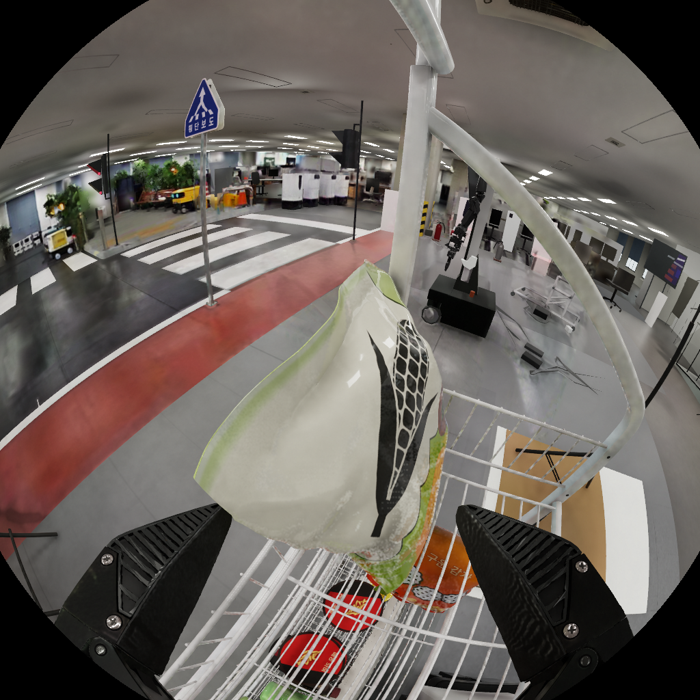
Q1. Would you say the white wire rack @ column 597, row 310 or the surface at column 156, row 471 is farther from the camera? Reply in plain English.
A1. For the white wire rack @ column 597, row 310 versus the surface at column 156, row 471, the deeper object is the surface at column 156, row 471.

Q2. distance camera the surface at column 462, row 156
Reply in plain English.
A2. The distance between the lens and the surface at column 462, row 156 is 5.3 in.

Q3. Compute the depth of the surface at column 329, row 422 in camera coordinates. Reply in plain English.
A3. The camera sees the surface at column 329, row 422 at a depth of 3.7 in.

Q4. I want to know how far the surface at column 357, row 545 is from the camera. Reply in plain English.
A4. The image puts the surface at column 357, row 545 at a depth of 3.7 in.

